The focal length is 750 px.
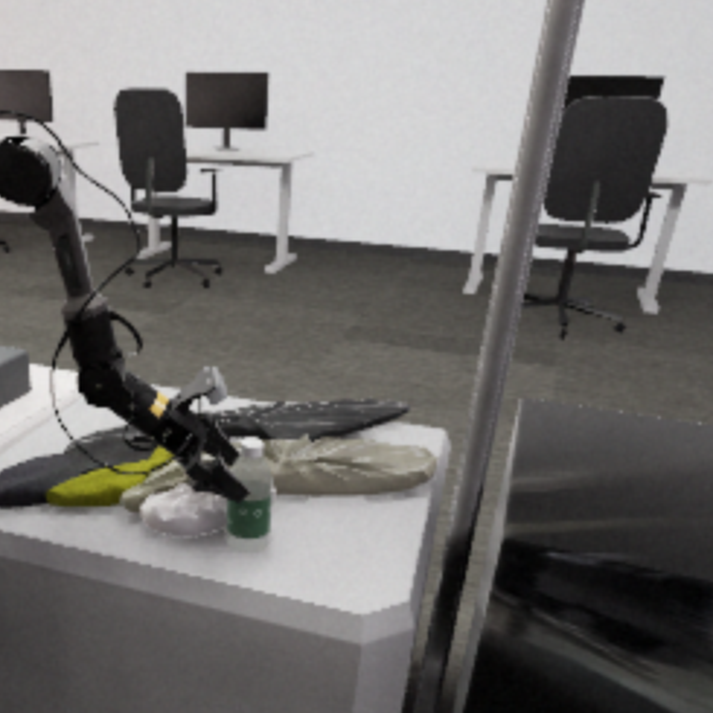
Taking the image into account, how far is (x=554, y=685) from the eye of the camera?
0.96 metres

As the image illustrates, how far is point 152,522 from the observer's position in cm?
101.3

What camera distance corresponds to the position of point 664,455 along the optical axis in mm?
1205

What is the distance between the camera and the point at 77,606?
98.4 cm

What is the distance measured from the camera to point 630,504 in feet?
3.42

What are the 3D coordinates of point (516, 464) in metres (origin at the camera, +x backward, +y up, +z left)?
(-1.128, -0.162, -0.219)

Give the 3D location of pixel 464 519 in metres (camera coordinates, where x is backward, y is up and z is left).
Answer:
(-1.027, -0.223, -0.137)

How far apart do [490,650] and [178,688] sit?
0.43 meters

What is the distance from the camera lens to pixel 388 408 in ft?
4.87

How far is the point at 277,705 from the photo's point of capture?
3.176 ft

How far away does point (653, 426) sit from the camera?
1312mm
